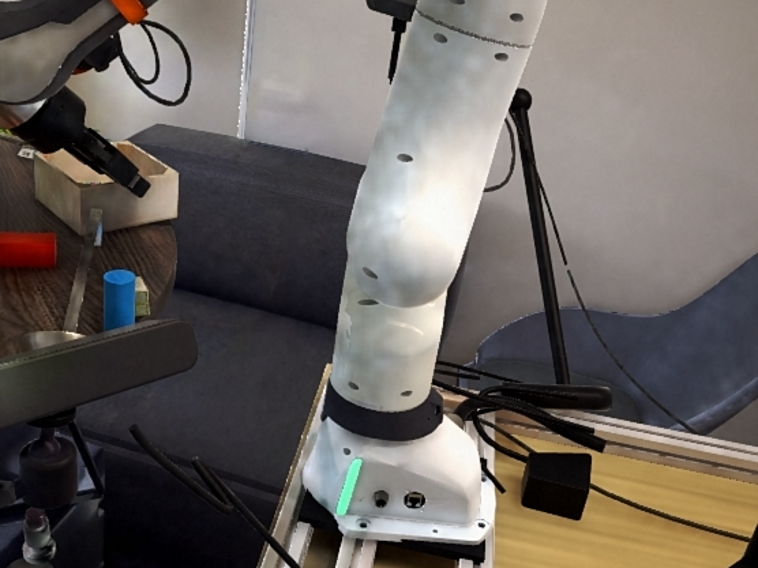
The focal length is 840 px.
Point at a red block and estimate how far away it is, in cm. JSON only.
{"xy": [12, 251], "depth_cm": 89.7}
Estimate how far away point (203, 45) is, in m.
2.235
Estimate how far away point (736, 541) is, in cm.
102.4
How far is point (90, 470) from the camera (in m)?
1.185
